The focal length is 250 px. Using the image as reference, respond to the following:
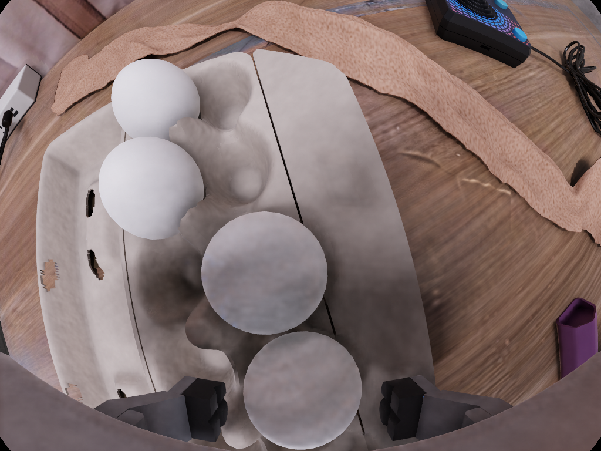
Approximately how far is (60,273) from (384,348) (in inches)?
8.40

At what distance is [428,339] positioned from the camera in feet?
0.27

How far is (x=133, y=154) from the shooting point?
74 millimetres

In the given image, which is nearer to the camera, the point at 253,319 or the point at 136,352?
the point at 253,319

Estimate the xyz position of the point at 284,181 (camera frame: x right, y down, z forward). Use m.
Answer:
(-0.007, -0.019, 0.106)

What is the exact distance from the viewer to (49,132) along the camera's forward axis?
0.570ft

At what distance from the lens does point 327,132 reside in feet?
0.34

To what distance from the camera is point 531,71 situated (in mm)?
148

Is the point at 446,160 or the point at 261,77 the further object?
the point at 446,160

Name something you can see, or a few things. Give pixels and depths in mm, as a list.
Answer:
- tan adhesive wrap [374,64]: 148 mm
- white egg [290,400]: 58 mm

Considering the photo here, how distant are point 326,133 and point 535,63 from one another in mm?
290

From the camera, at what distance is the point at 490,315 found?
0.397ft

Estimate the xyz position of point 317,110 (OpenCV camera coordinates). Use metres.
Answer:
(0.008, -0.051, 0.105)

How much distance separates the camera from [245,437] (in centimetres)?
7.1

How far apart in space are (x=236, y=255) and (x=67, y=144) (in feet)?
0.63

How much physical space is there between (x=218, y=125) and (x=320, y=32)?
10.8 centimetres

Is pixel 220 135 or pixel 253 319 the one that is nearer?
pixel 253 319

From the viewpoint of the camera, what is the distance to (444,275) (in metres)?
0.13
